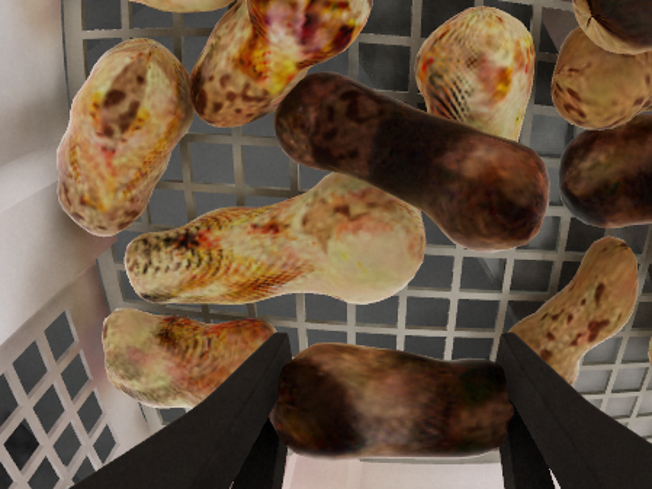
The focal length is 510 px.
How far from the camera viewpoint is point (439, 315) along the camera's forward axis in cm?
62.4

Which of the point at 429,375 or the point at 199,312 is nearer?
the point at 429,375

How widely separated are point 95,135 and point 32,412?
0.099 meters

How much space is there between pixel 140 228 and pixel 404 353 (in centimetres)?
10.7

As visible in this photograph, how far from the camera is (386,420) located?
0.094 meters

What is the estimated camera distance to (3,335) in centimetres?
12.2

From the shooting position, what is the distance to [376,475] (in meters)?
0.206

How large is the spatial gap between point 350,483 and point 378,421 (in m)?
0.124

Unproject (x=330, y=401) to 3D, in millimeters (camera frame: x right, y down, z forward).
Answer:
(1, 30, 93)

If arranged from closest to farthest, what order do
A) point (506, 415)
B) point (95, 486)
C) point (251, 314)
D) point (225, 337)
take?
1. point (95, 486)
2. point (506, 415)
3. point (225, 337)
4. point (251, 314)

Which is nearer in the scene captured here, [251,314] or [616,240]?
[616,240]

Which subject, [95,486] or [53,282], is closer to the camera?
[95,486]

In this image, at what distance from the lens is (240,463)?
7.6cm

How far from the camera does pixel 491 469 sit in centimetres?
20.4

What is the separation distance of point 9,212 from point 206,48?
7.0 cm

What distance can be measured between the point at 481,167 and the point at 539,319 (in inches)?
3.03

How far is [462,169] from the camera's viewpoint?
0.101 m

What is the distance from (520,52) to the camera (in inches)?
4.16

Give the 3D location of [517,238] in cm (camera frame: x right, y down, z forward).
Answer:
(4.0, -0.1, 10.1)

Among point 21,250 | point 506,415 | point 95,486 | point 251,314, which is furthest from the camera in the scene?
point 251,314

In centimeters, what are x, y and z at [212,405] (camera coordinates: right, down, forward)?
(-1.8, 2.6, 7.8)

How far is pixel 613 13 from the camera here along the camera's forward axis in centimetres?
8.2

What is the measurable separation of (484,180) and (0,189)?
12.6cm
